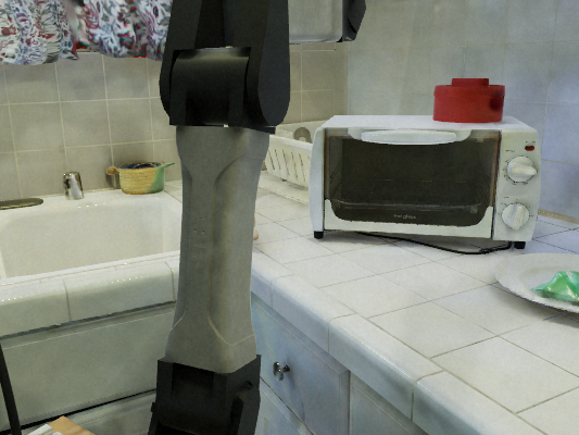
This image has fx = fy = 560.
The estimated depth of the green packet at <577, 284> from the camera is 71 cm.
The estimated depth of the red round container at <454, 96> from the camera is 96 cm.
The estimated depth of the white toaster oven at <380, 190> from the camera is 94 cm.
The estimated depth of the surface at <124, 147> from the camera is 140 cm.
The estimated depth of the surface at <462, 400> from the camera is 52 cm.
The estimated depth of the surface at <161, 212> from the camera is 132 cm.
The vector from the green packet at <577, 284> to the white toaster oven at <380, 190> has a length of 33 cm.
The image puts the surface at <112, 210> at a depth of 131 cm.
